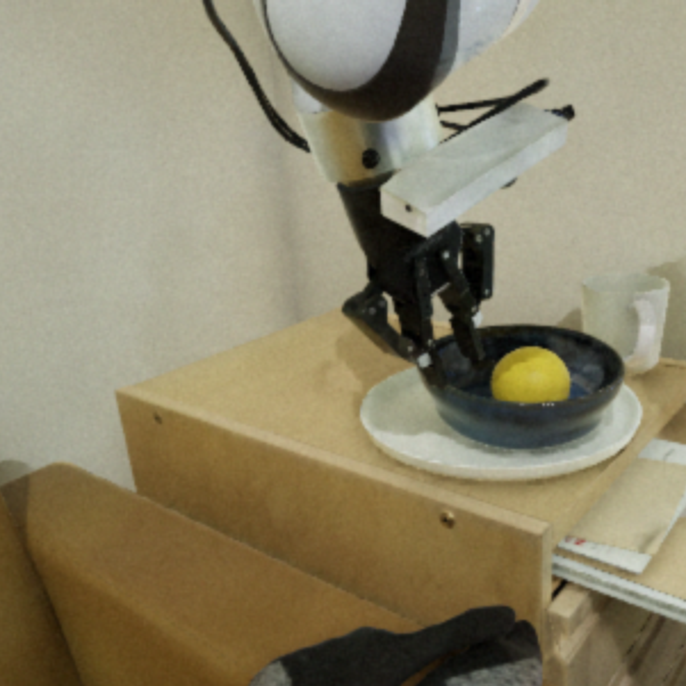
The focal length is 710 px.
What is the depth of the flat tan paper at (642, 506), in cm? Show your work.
True size ≈ 6.2 cm
Opposite edges: (606, 490), (672, 520)
Size in the image = √((672 - 606)² + (520 - 490)²) = 72 px
Depth = focal length · true size / size in the image = 710 · 6.2 / 72 = 61.1 cm
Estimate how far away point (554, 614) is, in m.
0.528
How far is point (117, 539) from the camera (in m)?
0.607
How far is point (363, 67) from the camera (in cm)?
30.7
